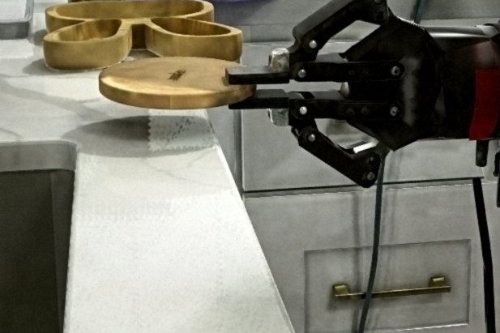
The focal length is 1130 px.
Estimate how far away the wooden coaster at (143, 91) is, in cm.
67.8
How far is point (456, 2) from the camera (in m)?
1.375
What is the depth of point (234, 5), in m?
1.327
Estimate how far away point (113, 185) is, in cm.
58.7
